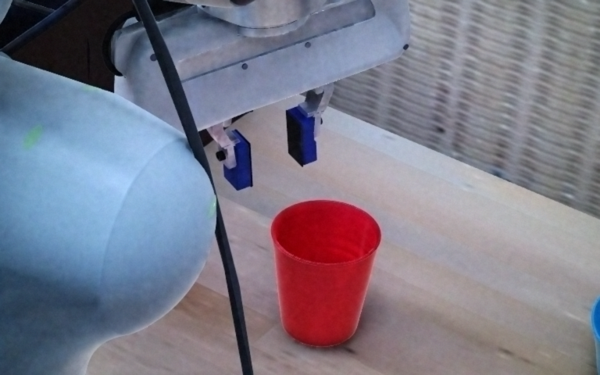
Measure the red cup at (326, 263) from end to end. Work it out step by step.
True span ≈ 10.4 cm
Endpoints: (326, 200), (326, 346)
Span in pixels = 346 − 200 = 146 px
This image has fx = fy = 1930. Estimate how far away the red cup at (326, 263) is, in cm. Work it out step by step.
Depth = focal length × true span / span in pixels = 1930 × 10.4 / 146 = 137.5 cm
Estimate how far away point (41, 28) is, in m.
1.314
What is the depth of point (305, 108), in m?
1.265
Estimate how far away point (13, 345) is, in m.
0.880
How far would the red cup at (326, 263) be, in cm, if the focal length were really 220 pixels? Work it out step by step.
Depth = focal length × true span / span in pixels = 220 × 10.4 / 146 = 15.7 cm
